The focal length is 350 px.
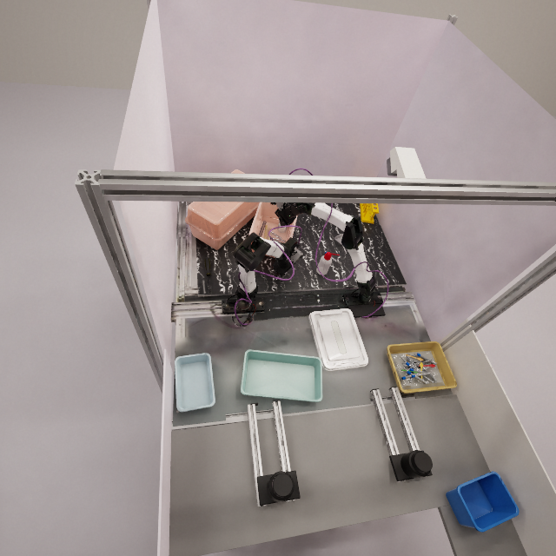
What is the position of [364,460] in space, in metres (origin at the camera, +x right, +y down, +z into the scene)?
(0.332, 0.703, 1.328)

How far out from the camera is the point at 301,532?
1169mm

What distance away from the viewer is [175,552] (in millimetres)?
1091

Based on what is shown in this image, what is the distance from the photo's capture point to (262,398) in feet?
4.630

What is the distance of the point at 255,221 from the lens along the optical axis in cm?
179.7

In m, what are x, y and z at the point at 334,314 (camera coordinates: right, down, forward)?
(0.271, 0.174, 1.669)

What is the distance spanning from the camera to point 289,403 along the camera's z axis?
141.5 centimetres

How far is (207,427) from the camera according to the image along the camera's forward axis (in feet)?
4.317

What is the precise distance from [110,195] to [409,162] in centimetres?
62.8

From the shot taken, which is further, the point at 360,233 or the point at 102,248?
the point at 360,233

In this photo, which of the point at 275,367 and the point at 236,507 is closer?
the point at 236,507

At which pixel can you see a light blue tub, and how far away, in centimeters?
(192, 372), 142.9 centimeters

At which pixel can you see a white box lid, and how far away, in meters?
(340, 340), 1.594 meters

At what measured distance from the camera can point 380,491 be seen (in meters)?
1.276

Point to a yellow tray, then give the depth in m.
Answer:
(453, 384), 1.519 m

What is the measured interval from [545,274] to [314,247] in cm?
106.1

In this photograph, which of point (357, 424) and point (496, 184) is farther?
point (357, 424)

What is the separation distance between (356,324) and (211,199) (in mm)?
1194

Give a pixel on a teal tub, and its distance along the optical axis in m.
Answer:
[276,377], 1.467 m

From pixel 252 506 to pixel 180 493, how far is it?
251 mm

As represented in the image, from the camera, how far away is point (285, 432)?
1347 millimetres
